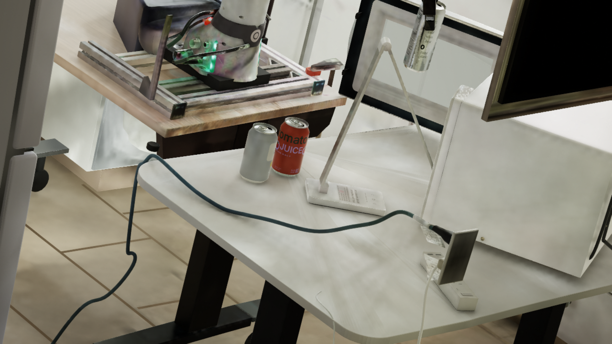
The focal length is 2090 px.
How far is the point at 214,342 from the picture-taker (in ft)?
17.96

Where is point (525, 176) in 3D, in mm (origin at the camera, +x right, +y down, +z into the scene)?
(466, 10, 4448)

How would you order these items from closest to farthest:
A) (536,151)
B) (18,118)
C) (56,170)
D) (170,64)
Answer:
(18,118), (536,151), (170,64), (56,170)

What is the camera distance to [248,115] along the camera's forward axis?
493.6 centimetres

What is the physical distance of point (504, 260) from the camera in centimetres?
451.7

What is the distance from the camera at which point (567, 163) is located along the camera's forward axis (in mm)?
4405

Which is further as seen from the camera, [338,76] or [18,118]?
[338,76]

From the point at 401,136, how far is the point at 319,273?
0.86 m

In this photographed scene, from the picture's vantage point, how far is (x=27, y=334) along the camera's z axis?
5.29 m

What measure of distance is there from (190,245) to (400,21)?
48.04 inches

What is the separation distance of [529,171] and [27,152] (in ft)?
3.88

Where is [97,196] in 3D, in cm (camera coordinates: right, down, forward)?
(-60.9, 7.2, 611.6)

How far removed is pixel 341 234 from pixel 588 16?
79.0cm

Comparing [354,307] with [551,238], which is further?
[551,238]

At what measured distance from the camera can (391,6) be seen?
16.476 ft

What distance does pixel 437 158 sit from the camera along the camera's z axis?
4513mm

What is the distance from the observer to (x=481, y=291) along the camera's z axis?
4.35 meters
